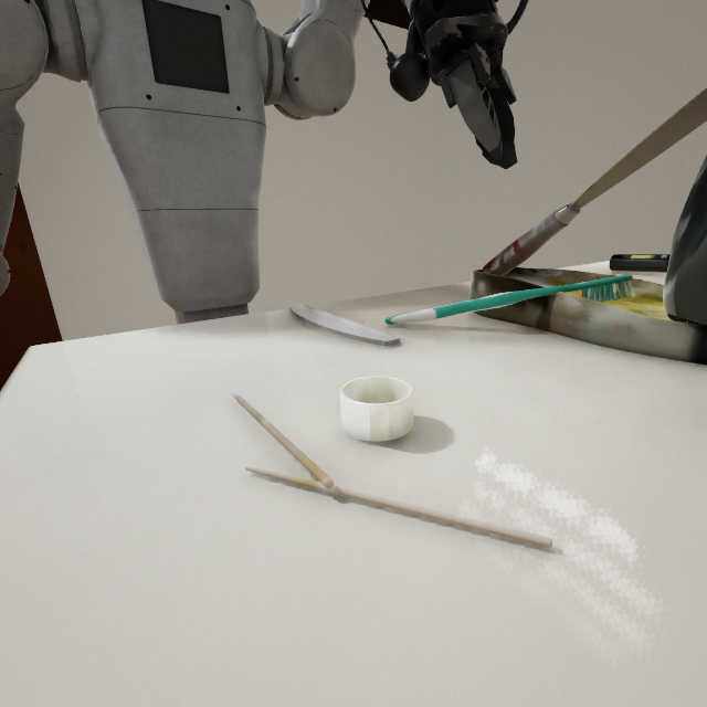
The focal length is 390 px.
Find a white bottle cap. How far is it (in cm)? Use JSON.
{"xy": [378, 404], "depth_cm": 15.0}
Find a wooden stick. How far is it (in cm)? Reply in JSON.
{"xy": [397, 505], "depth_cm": 11.7}
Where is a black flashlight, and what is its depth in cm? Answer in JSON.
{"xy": [645, 263], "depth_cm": 57.8}
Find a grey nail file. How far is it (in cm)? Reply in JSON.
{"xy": [314, 317], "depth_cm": 36.3}
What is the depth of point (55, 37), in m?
0.42
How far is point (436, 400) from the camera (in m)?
0.19
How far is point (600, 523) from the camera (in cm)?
11.1
